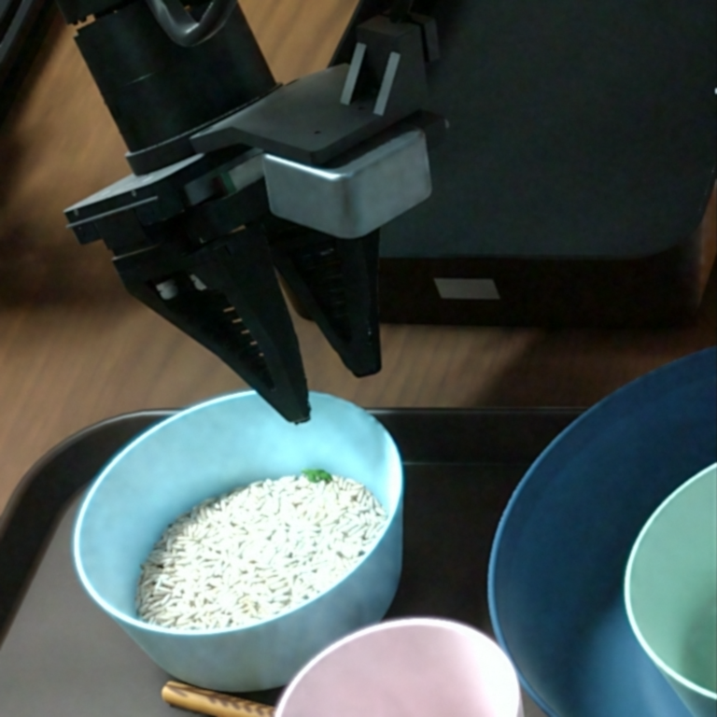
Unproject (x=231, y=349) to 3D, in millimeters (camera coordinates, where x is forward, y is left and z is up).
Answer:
(952, 45, 3)

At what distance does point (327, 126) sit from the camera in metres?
0.875

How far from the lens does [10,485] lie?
1064mm

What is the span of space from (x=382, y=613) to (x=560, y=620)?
68 mm

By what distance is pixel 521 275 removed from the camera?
1029 mm

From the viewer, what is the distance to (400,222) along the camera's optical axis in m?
1.123

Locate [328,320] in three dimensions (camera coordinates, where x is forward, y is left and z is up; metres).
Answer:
(0.975, 0.011, 0.014)

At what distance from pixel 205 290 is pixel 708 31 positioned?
1.047 feet

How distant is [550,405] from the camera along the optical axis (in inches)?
40.17

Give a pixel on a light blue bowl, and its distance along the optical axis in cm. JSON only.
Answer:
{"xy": [133, 498], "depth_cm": 98.4}

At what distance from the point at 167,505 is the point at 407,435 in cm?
9.3

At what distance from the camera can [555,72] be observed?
117.3cm

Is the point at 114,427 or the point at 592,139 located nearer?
the point at 114,427

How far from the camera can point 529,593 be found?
0.902 m

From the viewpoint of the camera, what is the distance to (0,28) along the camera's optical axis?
4.236ft

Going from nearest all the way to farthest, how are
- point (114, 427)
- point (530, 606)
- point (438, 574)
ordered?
point (530, 606)
point (438, 574)
point (114, 427)

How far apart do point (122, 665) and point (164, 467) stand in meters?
0.075

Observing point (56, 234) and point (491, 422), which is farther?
point (56, 234)

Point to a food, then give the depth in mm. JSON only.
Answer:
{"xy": [158, 583], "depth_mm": 976}
